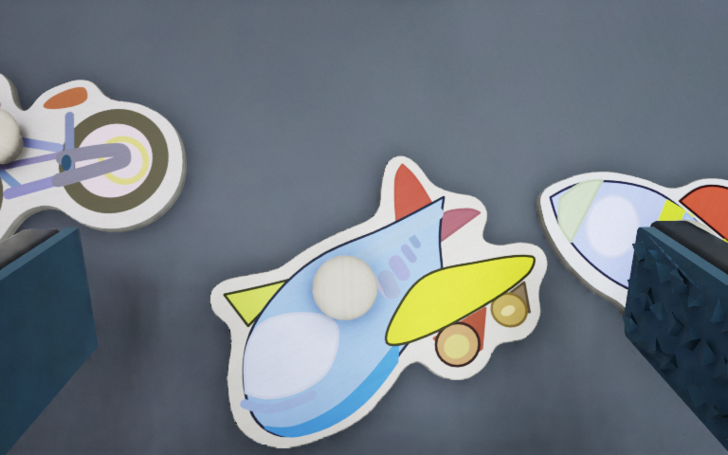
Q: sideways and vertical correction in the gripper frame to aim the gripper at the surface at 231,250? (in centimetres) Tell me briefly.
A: Move the gripper 3 centimetres left and 1 centimetre down.
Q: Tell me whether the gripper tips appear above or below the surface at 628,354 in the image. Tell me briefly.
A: In the image, the gripper tips are above the surface at 628,354.
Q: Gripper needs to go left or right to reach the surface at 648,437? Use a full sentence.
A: In this image, the surface at 648,437 sits on the gripper's right.
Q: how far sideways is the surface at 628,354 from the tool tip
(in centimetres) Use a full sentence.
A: The TCP must translate sideways to align with the surface at 628,354, by 6 centimetres right.
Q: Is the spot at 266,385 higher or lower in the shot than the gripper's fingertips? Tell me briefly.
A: In the shot, the spot at 266,385 appears lower than the gripper's fingertips.
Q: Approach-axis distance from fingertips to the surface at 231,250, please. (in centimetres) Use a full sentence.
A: The gripper's remaining advance to be level with the surface at 231,250 is 4 centimetres.
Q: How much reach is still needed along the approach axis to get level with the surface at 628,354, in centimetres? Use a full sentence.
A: The forward offset of the surface at 628,354 from the gripper's fingertips along the approach axis is 3 centimetres.
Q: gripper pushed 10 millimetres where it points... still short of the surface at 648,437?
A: Yes
